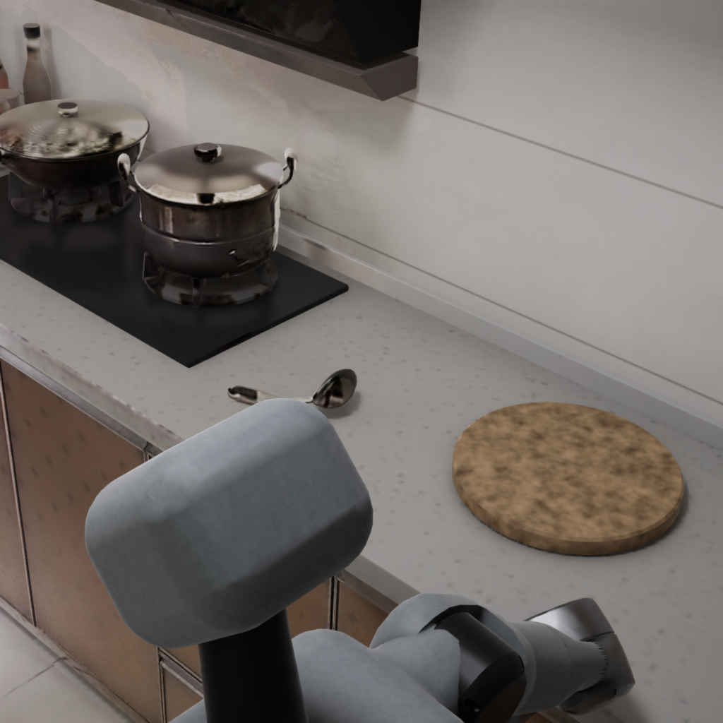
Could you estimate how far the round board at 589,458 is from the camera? It's 1.77 meters away.
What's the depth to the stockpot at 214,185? Depth: 2.05 meters.
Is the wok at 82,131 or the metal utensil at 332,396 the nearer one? That's the metal utensil.
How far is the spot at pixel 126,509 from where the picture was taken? Roughly 0.72 meters from the viewpoint.
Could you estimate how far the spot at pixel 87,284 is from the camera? Roughly 2.19 meters from the viewpoint.
